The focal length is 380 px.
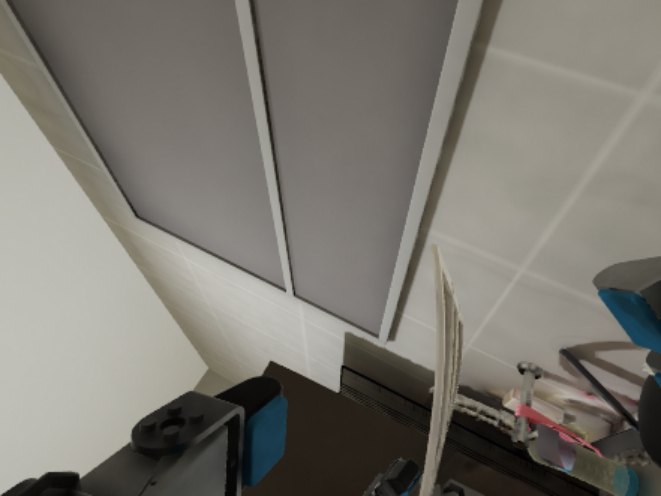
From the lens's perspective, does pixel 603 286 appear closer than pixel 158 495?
No

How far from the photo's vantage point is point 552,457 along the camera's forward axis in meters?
0.656

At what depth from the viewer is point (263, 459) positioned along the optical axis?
135 mm

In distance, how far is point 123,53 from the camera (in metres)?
0.687

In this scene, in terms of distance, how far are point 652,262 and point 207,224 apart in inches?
40.32

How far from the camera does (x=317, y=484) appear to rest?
0.947m

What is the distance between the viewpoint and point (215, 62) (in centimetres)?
58.4

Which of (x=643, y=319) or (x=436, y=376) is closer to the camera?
(x=643, y=319)

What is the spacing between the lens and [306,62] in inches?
19.41

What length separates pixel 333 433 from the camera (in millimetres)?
1002

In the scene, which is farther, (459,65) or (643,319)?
(459,65)

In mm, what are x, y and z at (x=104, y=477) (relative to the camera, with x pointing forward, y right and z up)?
(104, -50, -51)

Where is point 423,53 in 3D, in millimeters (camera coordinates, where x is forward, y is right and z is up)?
(397, 108, 221)

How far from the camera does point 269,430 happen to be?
135 mm

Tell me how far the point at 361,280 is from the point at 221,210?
1.234 feet

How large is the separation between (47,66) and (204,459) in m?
1.016

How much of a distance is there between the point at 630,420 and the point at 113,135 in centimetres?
119.3
